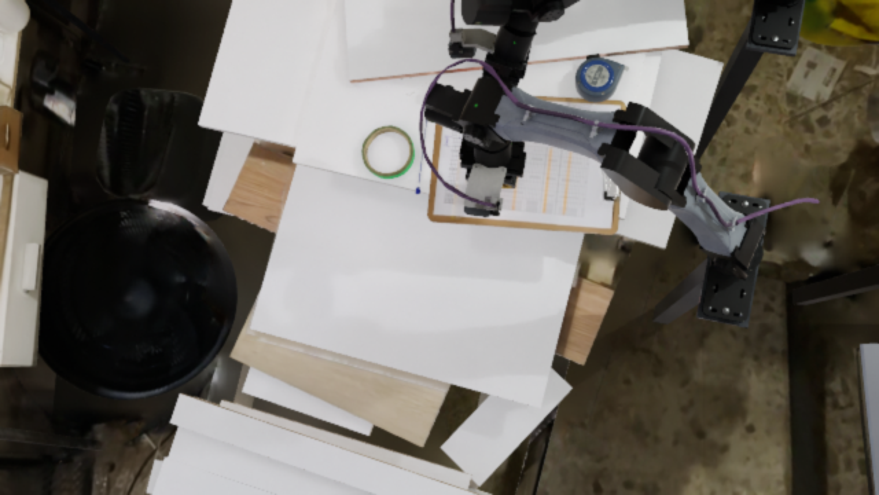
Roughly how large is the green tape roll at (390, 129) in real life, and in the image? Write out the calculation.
Actual size ≈ 9.2 cm
Edge pixels: (387, 125), (387, 178)
Size in the image = 178 - 125 = 53 px
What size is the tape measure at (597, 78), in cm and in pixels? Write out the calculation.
Actual size ≈ 7.6 cm
Edge pixels: (585, 98), (609, 59)
Size in the image = sqrt((609 - 585)^2 + (98 - 59)^2) = 46 px
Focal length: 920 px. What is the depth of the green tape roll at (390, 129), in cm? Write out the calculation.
Distance = focal length * actual size / size in the image = 920 * 9.2 / 53 = 159.7 cm
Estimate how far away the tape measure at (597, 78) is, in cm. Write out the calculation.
Distance = focal length * actual size / size in the image = 920 * 7.6 / 46 = 152.0 cm
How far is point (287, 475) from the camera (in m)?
1.806
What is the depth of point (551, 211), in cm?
154.3
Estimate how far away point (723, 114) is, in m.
2.138
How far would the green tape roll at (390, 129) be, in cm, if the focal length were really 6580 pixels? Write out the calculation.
Distance = focal length * actual size / size in the image = 6580 * 9.2 / 53 = 1142.2 cm
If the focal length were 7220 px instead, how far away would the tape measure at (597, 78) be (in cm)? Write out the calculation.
Distance = focal length * actual size / size in the image = 7220 * 7.6 / 46 = 1192.9 cm
